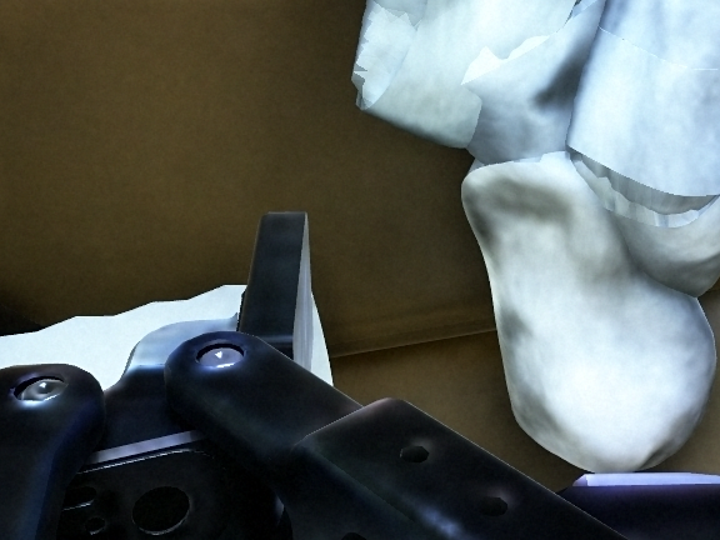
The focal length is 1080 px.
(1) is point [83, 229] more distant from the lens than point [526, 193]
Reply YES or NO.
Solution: YES
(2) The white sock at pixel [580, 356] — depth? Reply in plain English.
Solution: Relative to the camera, the white sock at pixel [580, 356] sits at a depth of 283 millimeters.
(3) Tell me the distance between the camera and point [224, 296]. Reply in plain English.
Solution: From the lens, point [224, 296] is about 310 millimeters away.
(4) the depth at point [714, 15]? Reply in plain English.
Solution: The camera sees point [714, 15] at a depth of 246 millimeters.
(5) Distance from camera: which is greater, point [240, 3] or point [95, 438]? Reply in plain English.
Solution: In this photo, of point [240, 3] and point [95, 438], the more distant one is point [240, 3].
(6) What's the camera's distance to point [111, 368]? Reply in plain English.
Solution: The scene depth at point [111, 368] is 299 millimeters.
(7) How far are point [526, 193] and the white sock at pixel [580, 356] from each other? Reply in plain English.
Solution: Going straight from point [526, 193] to the white sock at pixel [580, 356] covers 45 millimeters.
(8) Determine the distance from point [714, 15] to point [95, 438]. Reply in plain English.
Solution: A straight line from point [714, 15] to point [95, 438] would be 190 millimeters long.
